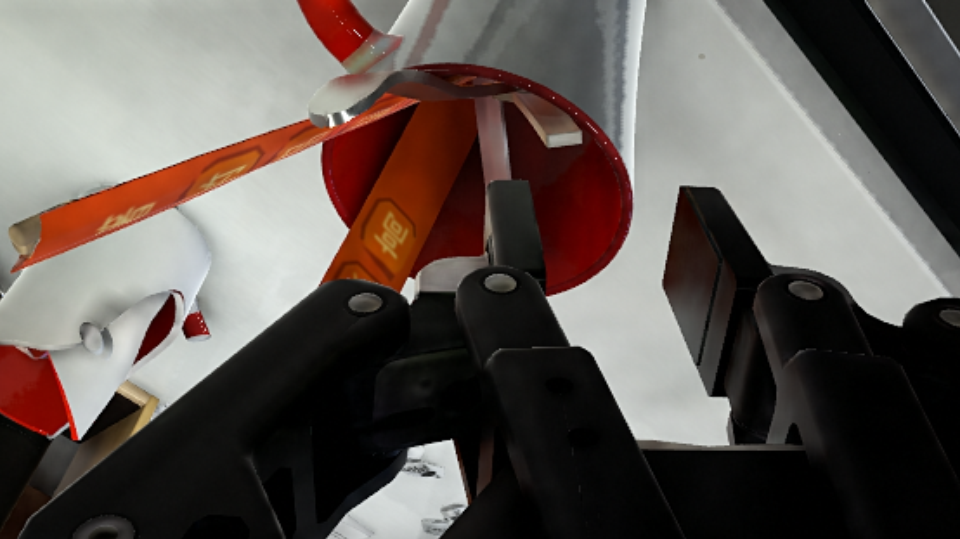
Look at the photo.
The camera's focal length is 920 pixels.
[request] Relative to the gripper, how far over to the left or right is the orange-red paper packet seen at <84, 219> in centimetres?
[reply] 9.8 to the left
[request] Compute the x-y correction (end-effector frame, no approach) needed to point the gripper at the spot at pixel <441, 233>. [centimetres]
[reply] 2.8 to the left; 5.9 down
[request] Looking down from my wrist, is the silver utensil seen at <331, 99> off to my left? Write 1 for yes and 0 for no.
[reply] 1
